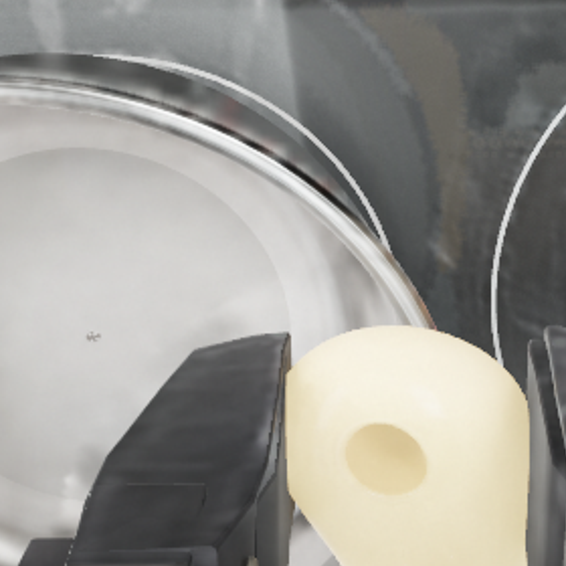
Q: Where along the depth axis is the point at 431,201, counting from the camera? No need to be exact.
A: 24 centimeters.
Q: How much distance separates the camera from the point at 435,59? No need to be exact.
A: 23 centimeters.
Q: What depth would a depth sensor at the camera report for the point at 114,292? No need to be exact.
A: 24 centimeters.
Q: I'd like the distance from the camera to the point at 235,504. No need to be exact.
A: 13 centimeters.
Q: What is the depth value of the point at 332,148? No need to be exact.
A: 23 centimeters.
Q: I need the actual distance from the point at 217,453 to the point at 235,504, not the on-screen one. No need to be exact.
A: 1 centimeter.
